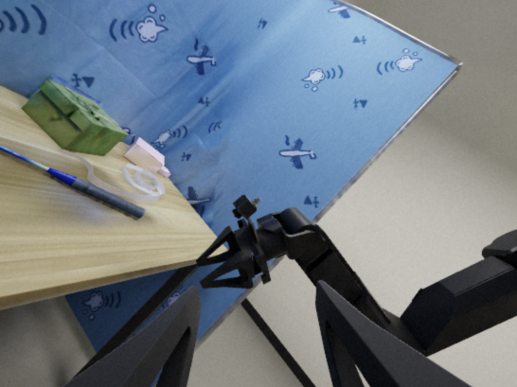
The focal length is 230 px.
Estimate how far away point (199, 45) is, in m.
0.888
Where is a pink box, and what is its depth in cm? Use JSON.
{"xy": [144, 156], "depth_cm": 83.6}
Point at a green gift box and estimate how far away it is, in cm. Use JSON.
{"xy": [60, 131], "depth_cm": 55.4}
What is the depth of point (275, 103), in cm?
101.9
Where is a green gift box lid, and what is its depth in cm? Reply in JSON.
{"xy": [78, 111], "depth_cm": 55.3}
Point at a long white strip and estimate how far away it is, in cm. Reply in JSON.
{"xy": [137, 174], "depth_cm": 73.9}
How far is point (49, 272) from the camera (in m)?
0.303
